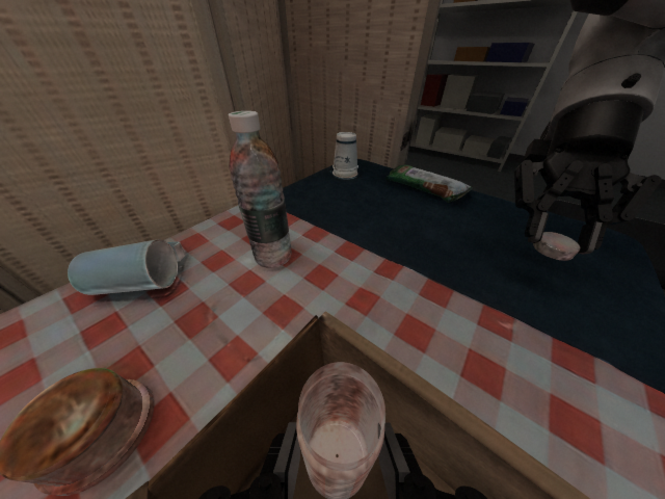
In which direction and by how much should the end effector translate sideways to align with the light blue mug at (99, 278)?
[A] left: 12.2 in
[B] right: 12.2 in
A
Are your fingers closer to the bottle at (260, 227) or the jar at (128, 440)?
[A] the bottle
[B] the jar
B
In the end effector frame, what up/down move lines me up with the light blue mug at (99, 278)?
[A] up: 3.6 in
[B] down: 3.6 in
A
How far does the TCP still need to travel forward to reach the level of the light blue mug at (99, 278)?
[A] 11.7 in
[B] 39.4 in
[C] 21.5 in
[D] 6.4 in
D
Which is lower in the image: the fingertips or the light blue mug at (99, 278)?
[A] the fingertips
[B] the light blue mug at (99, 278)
A
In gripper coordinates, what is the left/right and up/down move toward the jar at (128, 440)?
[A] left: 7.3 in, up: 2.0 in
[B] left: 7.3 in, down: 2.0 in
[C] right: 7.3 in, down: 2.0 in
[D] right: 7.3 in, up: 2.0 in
B
